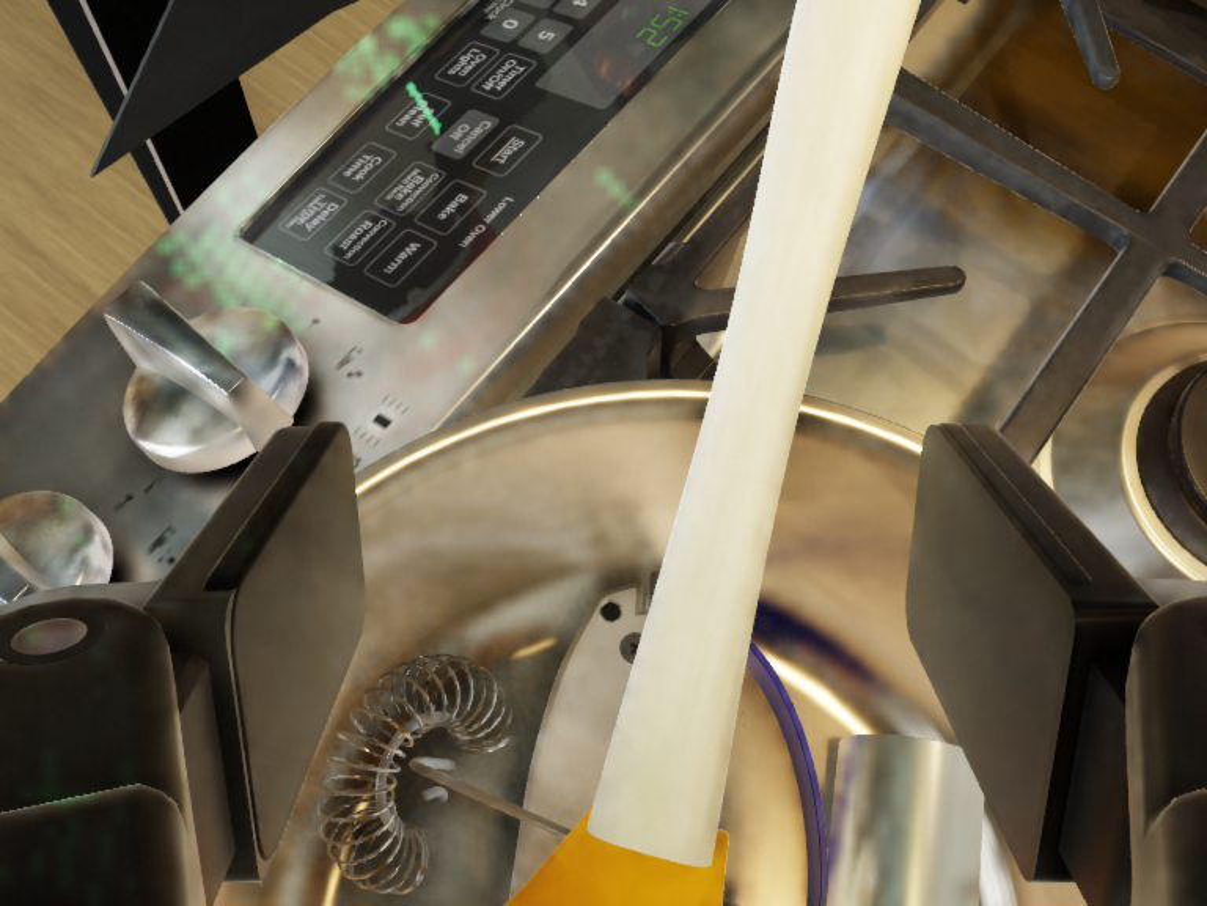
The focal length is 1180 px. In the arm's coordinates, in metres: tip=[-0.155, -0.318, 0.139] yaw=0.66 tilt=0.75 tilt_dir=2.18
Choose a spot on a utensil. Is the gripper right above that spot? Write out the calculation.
Utensil: at (767, 357)
Spot straight below the gripper: (585, 734)
Error right in the picture ≈ 0.024 m
Error up in the picture ≈ 0.041 m
Picture right, in the arm's axes = (cos(yaw), sin(yaw)) = (cos(0.66), sin(0.66)) = (0.790, 0.613)
Picture up, in the arm's axes = (-sin(yaw), cos(yaw)) = (-0.613, 0.790)
Move = error right × picture right + error up × picture up = 0.024 × (0.790, 0.613) + 0.041 × (-0.613, 0.790) = (-0.006, 0.047) m
Goal = tip + move = (-0.155, -0.318) + (-0.006, 0.047) = (-0.161, -0.271) m
Distance to move = √((-0.006)² + 0.047²) = 0.047 m
Lined up (within 0.02 m)? 0.047 ≥ 0.02, so no
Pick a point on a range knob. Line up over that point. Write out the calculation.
Range knob: at (179, 384)
Spot straight below the gripper: (585, 734)
Error right in the picture ≈ -0.107 m
Error up in the picture ≈ 0.095 m
Picture right, in the arm's axes = (cos(yaw), sin(yaw)) = (cos(0.66), sin(0.66)) = (0.790, 0.613)
Picture up, in the arm's axes = (-sin(yaw), cos(yaw)) = (-0.613, 0.790)
Move = error right × picture right + error up × picture up = -0.107 × (0.790, 0.613) + 0.095 × (-0.613, 0.790) = (-0.143, 0.009) m
Goal = tip + move = (-0.155, -0.318) + (-0.143, 0.009) = (-0.298, -0.309) m
Distance to move = √((-0.143)² + 0.009²) = 0.143 m
Lined up before the move (within 0.02 m)? 0.143 ≥ 0.02, so no
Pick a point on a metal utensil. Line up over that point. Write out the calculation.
Metal utensil: at (392, 749)
Spot straight below the gripper: (585, 734)
Error right in the picture ≈ -0.038 m
Error up in the picture ≈ -0.006 m
Picture right, in the arm's axes = (cos(yaw), sin(yaw)) = (cos(0.66), sin(0.66)) = (0.790, 0.613)
Picture up, in the arm's axes = (-sin(yaw), cos(yaw)) = (-0.613, 0.790)
Move = error right × picture right + error up × picture up = -0.038 × (0.790, 0.613) + (-0.006) × (-0.613, 0.790) = (-0.026, -0.028) m
Goal = tip + move = (-0.155, -0.318) + (-0.026, -0.028) = (-0.181, -0.346) m
Distance to move = √((-0.026)² + (-0.028)²) = 0.038 m
Lined up before the move (within 0.02 m)? 0.038 ≥ 0.02, so no
